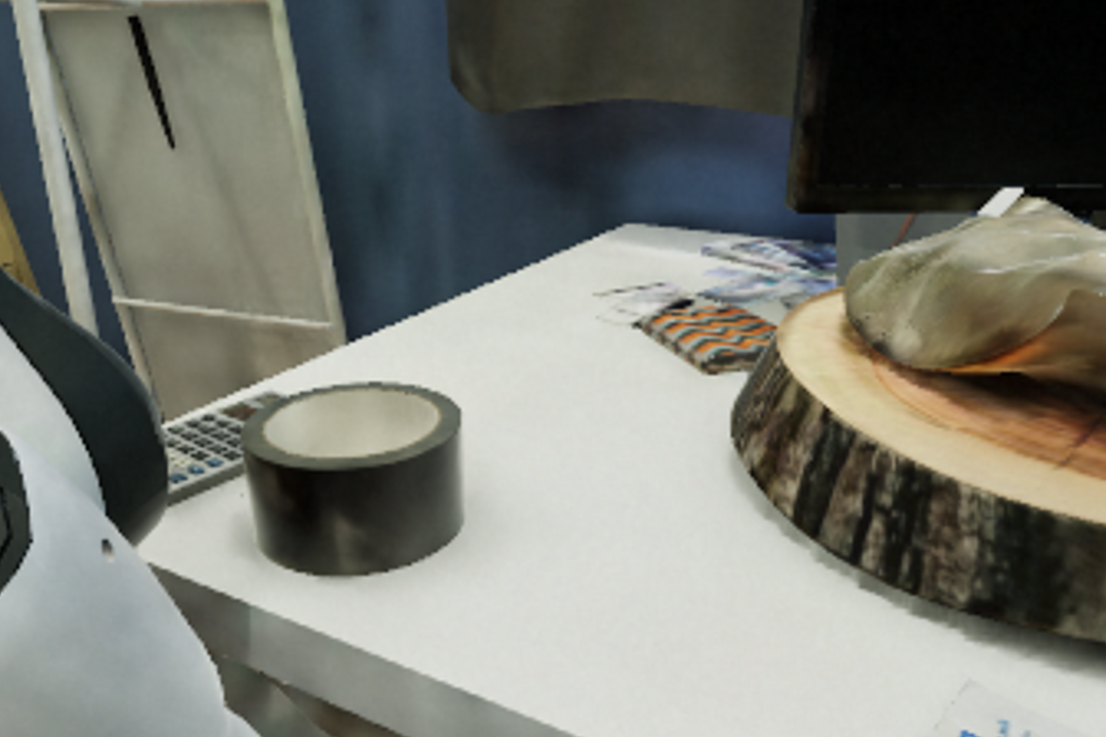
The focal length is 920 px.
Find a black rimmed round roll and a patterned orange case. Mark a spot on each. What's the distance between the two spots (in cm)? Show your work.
Black rimmed round roll: pixel (311, 478), depth: about 37.2 cm
Patterned orange case: pixel (696, 343), depth: about 62.5 cm
Gap in the image plane: about 20.6 cm
Depth gap = 62.5 - 37.2 = 25.3 cm
Total distance = sqrt(gap in the image plane^2 + depth gap^2) = sqrt(20.6^2 + 25.3^2) = 32.6 cm
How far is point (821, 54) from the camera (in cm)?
55.8
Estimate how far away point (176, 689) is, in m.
0.20
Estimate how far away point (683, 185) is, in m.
1.03
